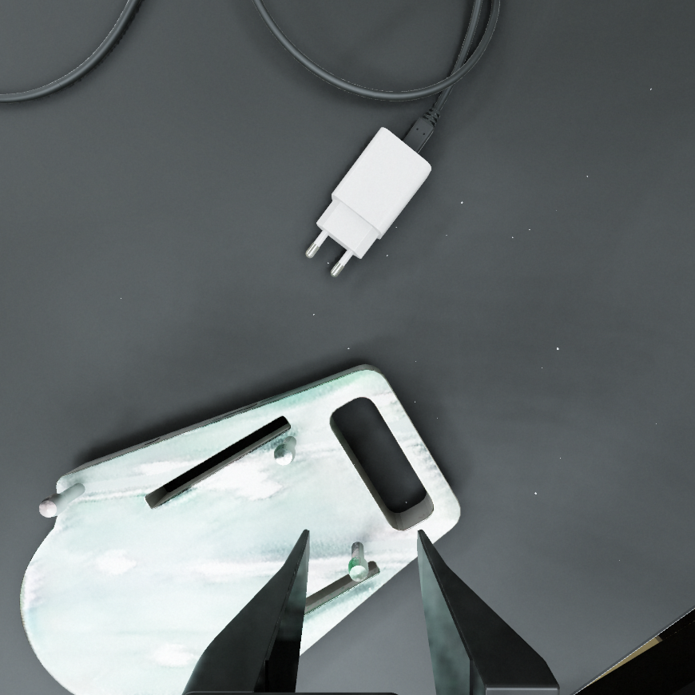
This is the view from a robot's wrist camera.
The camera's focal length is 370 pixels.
Input: Please report the distance between the lens and pixel <574, 506>.
A. 249 millimeters B. 129 millimeters
Output: A.
Input: From the camera, how far is the white plate near <137, 544>?
A. 231 millimeters B. 474 millimeters
Output: A.
Input: What is the depth value of pixel <305, 105>?
A. 227 millimeters B. 53 millimeters C. 86 millimeters D. 140 millimeters
Output: A.
Input: Checking: how far is the black charging cable near <446, 85> from pixel <161, 438>?
A. 275 millimeters B. 680 millimeters C. 433 millimeters
Output: A.
Input: Can you tell how far the black charging cable near <446, 85> is from the camera?
A. 210 millimeters B. 101 millimeters C. 438 millimeters D. 911 millimeters
Output: A.
